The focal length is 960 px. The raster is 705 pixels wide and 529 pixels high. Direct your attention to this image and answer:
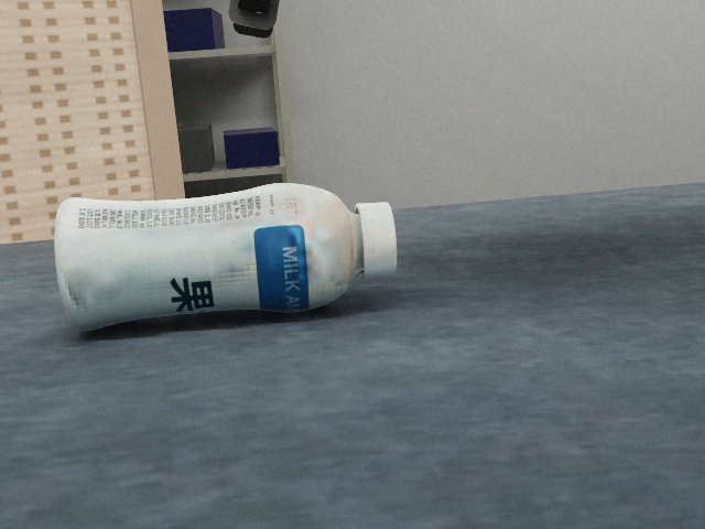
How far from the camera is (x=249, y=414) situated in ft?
1.18

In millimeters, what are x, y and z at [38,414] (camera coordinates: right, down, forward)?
(-124, 59, 376)

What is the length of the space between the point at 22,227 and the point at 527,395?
0.67 m

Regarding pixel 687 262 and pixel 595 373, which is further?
pixel 687 262

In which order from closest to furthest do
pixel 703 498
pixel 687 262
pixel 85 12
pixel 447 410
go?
pixel 703 498, pixel 447 410, pixel 687 262, pixel 85 12

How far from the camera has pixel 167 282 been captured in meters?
0.47

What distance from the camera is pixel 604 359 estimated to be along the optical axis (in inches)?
15.45

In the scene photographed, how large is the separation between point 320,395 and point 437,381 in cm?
4.7

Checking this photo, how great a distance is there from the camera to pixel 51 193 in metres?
0.91

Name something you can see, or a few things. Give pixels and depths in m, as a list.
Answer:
- white bottle [282,259]: 0.473 m

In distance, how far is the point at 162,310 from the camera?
0.49 metres

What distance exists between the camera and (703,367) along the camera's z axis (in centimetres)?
37.4

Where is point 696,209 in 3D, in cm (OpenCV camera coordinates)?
(26.4, -4.2, 73.4)

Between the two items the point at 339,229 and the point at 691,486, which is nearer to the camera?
the point at 691,486

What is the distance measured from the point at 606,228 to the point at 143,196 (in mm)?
489

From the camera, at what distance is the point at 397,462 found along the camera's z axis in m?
0.31

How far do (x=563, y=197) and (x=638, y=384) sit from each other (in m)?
0.50

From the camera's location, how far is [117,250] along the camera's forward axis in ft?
1.53
